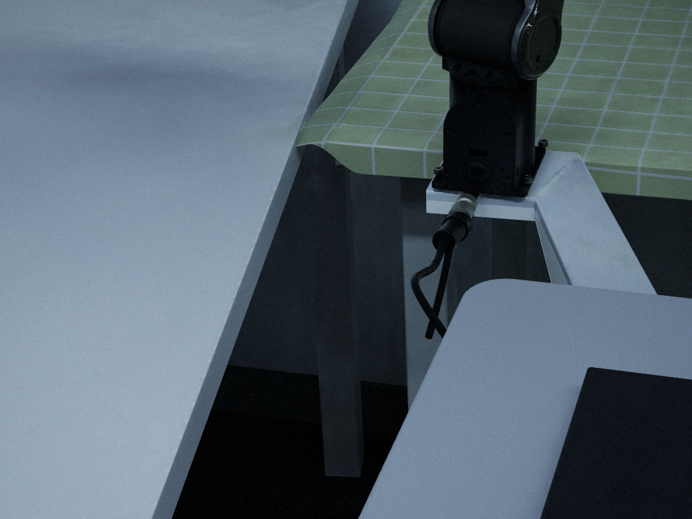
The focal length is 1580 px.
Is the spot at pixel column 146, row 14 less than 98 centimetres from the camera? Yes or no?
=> No
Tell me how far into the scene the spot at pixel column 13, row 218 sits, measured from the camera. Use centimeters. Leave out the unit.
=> 133
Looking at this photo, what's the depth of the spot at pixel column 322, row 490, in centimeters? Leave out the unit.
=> 220
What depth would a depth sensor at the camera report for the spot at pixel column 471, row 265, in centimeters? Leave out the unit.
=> 215
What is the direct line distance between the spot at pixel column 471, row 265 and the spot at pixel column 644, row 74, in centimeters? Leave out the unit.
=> 66
